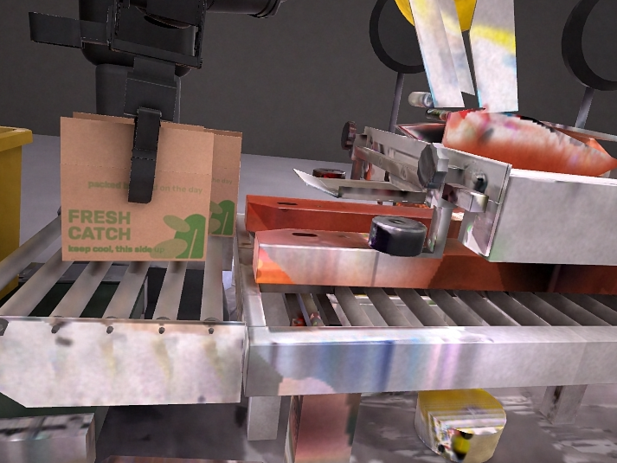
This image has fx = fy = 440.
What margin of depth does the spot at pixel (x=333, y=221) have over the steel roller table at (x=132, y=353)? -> 29.5 cm
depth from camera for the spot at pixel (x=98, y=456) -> 97.8 cm
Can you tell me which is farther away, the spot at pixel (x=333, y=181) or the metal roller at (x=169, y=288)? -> the spot at pixel (x=333, y=181)
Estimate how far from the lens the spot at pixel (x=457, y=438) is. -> 105.9 cm
